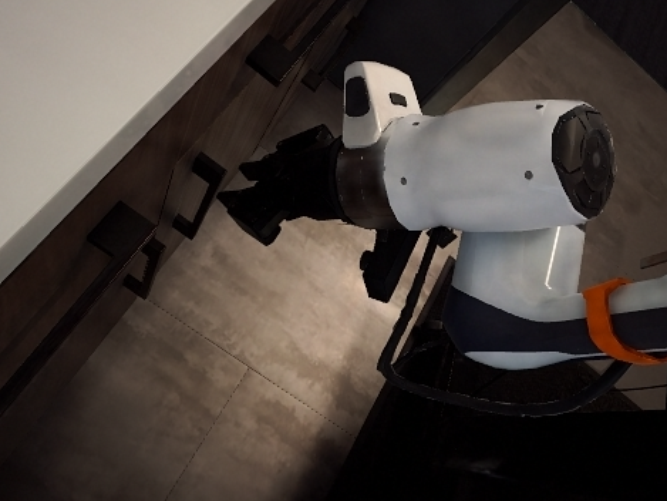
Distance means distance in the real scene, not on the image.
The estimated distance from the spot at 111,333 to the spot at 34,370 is 76.6 cm.
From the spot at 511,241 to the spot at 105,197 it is 27.9 cm.
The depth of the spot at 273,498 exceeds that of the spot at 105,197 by 73.0 cm.
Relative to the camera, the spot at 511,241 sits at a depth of 38.2 cm.
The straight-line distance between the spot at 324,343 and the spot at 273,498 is 33.8 cm.
